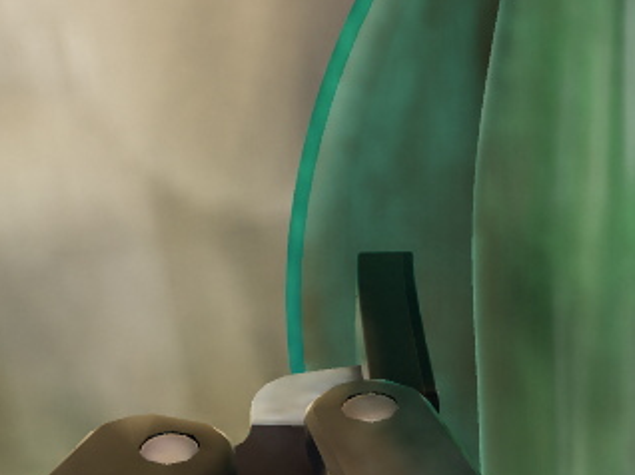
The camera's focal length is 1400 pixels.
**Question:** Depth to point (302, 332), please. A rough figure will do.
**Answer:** Point (302, 332) sits about 18 centimeters away.

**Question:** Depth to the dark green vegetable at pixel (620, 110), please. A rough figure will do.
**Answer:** The dark green vegetable at pixel (620, 110) sits about 15 centimeters away.

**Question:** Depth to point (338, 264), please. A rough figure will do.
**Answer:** Point (338, 264) sits about 19 centimeters away.

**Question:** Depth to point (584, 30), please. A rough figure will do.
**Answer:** Point (584, 30) sits about 15 centimeters away.

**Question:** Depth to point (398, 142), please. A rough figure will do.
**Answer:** Point (398, 142) sits about 19 centimeters away.

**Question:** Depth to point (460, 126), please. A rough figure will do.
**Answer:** Point (460, 126) sits about 19 centimeters away.

